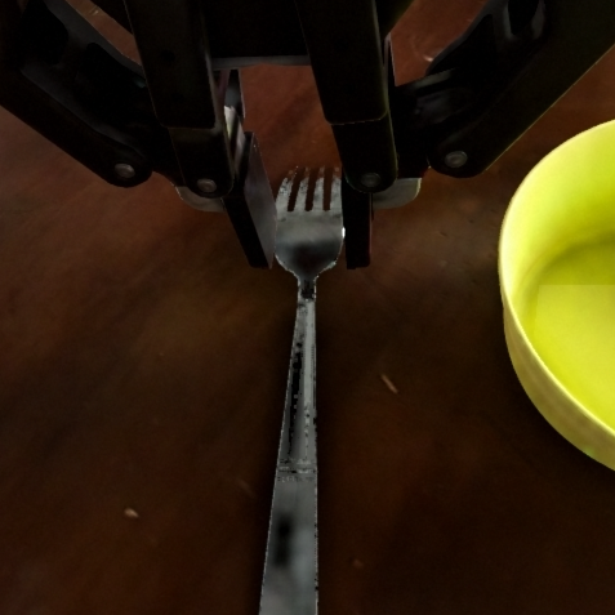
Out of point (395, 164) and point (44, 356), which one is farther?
point (44, 356)

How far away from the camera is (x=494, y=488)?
0.180 metres

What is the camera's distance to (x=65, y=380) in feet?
0.697

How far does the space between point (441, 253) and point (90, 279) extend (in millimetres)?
144

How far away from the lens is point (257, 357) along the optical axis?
21.0cm

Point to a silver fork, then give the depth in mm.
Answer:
(294, 544), 174 mm

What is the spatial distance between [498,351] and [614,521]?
6.3 centimetres

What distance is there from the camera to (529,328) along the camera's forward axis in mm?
202

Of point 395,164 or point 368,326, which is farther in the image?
point 368,326

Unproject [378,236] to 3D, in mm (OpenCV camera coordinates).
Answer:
(28, -28, 231)

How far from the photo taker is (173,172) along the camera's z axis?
0.140 metres

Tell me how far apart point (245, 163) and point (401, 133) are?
0.042m

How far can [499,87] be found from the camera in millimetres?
107

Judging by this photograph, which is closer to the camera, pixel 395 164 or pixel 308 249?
pixel 395 164

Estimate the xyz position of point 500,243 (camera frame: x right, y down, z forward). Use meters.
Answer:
(0.055, -0.018, 0.166)

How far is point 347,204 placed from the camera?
143 millimetres

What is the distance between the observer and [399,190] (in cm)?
14.1

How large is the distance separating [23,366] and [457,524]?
169 mm
